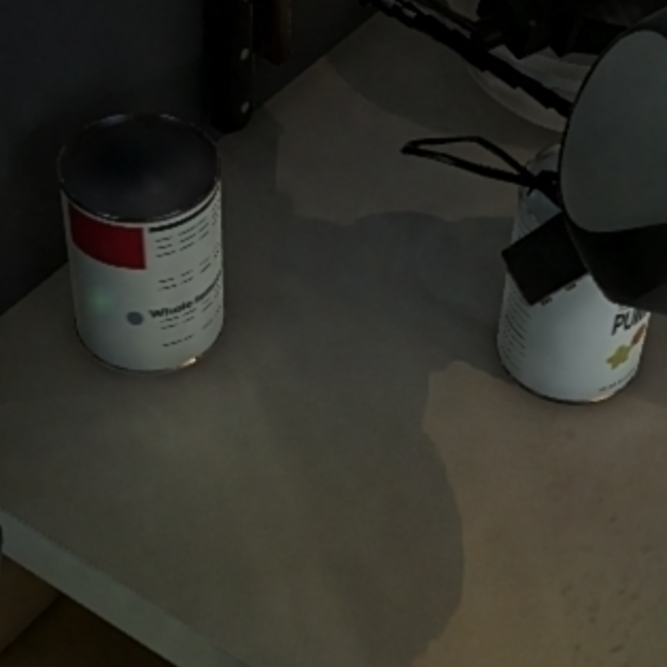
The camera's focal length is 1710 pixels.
i need the depth for the tomato can @ (122,196)
Use cm.
79.8 centimeters
Of the two, pixel (5,258) and pixel (648,5), which is closest to the camera?
Pixel (648,5)
Compute the depth of pixel (570,612) in camera coordinates. Use cm.
77.1 centimeters
